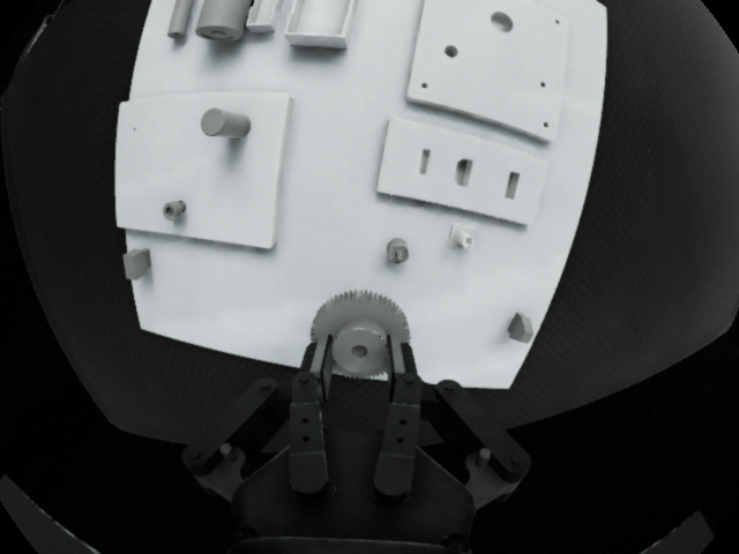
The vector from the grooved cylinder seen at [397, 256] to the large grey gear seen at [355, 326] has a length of 53mm.
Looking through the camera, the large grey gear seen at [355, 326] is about 168mm away.
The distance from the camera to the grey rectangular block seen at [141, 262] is 197mm.
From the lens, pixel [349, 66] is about 161mm away.
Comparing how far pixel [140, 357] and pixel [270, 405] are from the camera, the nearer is pixel [270, 405].
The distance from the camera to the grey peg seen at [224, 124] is 132mm.
